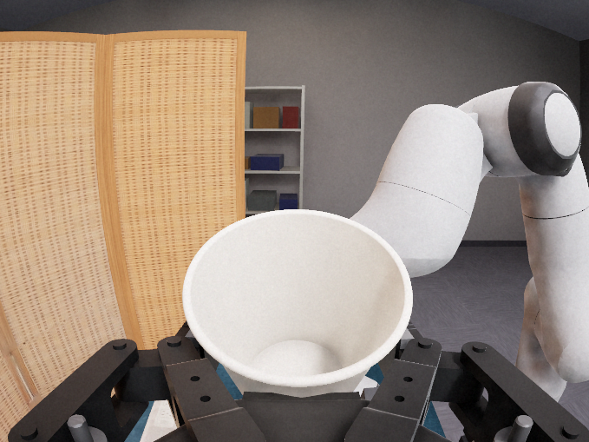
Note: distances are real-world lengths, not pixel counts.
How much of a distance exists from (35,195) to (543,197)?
1214 millimetres

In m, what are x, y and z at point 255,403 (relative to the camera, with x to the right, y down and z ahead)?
(-0.010, 0.045, 0.075)

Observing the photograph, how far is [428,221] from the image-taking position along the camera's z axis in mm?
294

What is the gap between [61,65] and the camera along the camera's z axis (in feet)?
2.617

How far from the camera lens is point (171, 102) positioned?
1.039m

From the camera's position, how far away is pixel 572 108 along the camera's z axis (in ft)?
0.819

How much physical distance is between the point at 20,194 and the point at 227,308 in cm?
103.1

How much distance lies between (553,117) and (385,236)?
0.211 metres

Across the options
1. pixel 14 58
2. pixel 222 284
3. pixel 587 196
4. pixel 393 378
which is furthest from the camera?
pixel 14 58

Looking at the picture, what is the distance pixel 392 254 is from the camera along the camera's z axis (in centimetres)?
11.4

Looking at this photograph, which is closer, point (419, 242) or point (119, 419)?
point (119, 419)

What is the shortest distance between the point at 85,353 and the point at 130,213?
1.828 ft

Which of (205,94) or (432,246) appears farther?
(205,94)

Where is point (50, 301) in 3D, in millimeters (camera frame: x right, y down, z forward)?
(-816, 259, 893)

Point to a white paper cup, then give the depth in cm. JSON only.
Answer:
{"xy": [305, 317], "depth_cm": 16.4}

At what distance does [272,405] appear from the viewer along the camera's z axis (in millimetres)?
74

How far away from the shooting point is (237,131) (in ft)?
3.738

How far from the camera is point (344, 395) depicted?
0.261 ft
